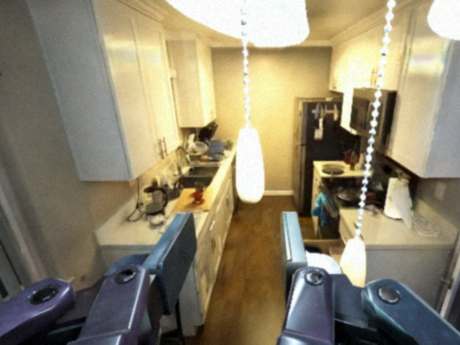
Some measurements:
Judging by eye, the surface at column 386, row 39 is 4.0 inches from the camera.
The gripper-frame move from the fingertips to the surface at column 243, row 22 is 0.1 inches right, 3.6 inches up and 1.0 inches forward.
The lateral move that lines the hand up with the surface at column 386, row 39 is 2.4 inches right.
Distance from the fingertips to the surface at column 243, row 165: 1.3 inches.
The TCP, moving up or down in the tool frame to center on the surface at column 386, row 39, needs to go 3.2 inches up.
